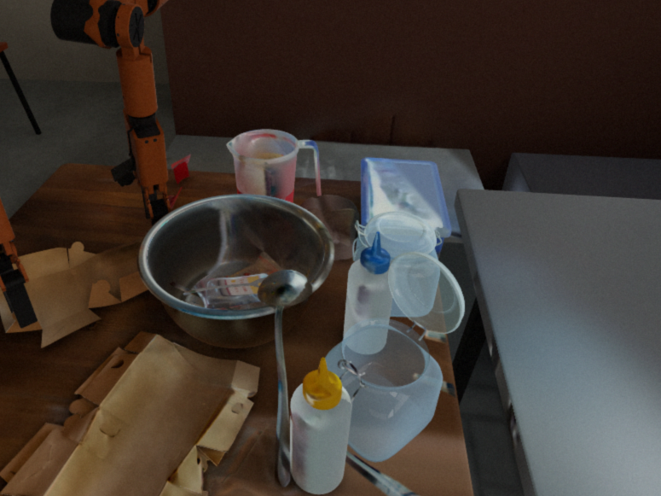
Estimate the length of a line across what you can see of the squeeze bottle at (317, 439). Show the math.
True size ≈ 5.4 cm
Opposite edges: (290, 437), (347, 442)
Size in pixels = √((347 - 290)² + (442 - 437)²) = 57 px
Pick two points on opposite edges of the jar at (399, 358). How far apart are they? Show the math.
True size ≈ 10.7 cm
Opposite edges: (353, 326), (440, 387)
Size in pixels = √((440 - 353)² + (387 - 326)²) = 106 px
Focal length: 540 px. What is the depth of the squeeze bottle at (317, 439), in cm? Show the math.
Distance from the camera = focal length · true size / size in pixels = 540 · 5.4 / 57 = 51.2 cm
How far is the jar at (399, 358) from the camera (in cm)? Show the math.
Distance from the camera = focal length · true size / size in pixels = 540 · 10.7 / 106 = 54.5 cm
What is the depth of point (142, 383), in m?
0.648
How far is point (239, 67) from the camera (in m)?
1.535
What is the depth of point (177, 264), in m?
0.793
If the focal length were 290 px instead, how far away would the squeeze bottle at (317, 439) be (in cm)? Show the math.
Distance from the camera = focal length · true size / size in pixels = 290 · 5.4 / 57 = 27.5 cm
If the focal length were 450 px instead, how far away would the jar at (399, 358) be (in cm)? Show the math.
Distance from the camera = focal length · true size / size in pixels = 450 · 10.7 / 106 = 45.4 cm
